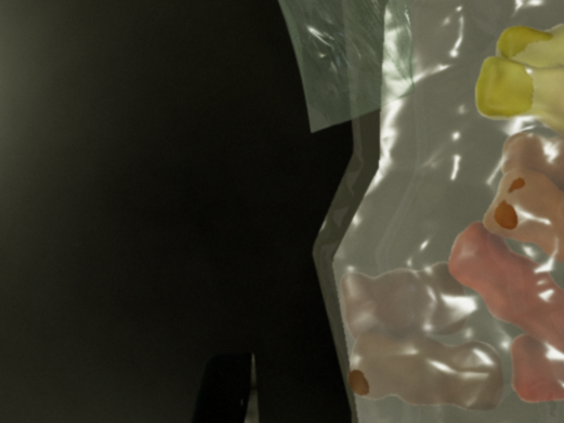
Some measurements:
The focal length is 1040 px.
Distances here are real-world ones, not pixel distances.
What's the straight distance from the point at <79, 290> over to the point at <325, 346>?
The point at <79, 290> and the point at <325, 346> sit about 4.9 centimeters from each other.
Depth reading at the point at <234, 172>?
The camera depth at the point at <234, 172> is 20.5 centimeters.
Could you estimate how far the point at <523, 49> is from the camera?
The point at <523, 49> has a depth from the camera of 18.5 centimeters.
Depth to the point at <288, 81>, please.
Measured from the camera, the point at <288, 81> is 20.6 centimeters away.
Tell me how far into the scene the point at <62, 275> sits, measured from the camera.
By my estimate, the point at <62, 275> is 20.5 centimeters from the camera.
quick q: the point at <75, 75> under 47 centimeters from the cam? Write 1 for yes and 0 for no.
1
